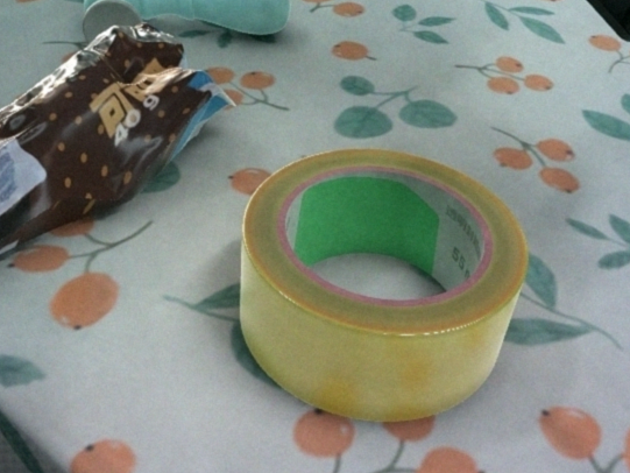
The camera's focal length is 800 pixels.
* **farthest of the brown snack bag @ (103, 135) and the yellow tape roll @ (409, 379):** the brown snack bag
* **farthest of the point at (539, 170) and the point at (23, 223):** the point at (539, 170)
* **farthest of the point at (155, 309) and the point at (380, 364):** the point at (155, 309)
* **distance from camera to the point at (121, 273):** 0.329 metres
* **distance the brown snack bag @ (103, 135) to the yellow tape roll @ (409, 379):** 0.172 metres
* **3D dist the point at (411, 231) to the point at (121, 273):** 0.123 metres
* **camera range to the point at (310, 200):** 0.318 metres
* **the point at (411, 231) camera depth:** 0.338 metres
